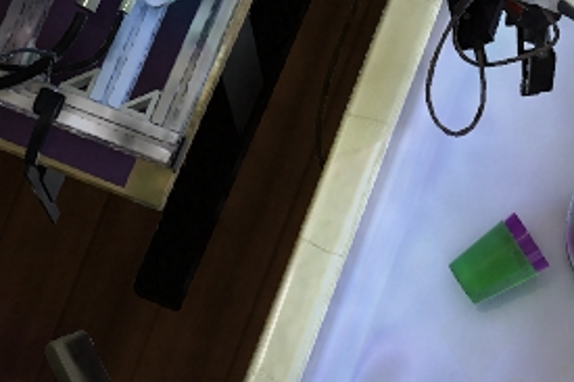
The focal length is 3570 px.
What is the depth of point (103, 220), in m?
5.029
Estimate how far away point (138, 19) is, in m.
4.107
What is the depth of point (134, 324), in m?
4.989
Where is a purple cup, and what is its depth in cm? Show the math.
Location: (533, 257)
Endpoints: (509, 217), (543, 269)
Span in the image = sqrt((543 - 509)^2 + (269 - 217)^2) = 62 px
Real span ≈ 7.2 cm
Depth = focal length * real span / span in the image = 3570 * 7.2 / 62 = 414.6 cm
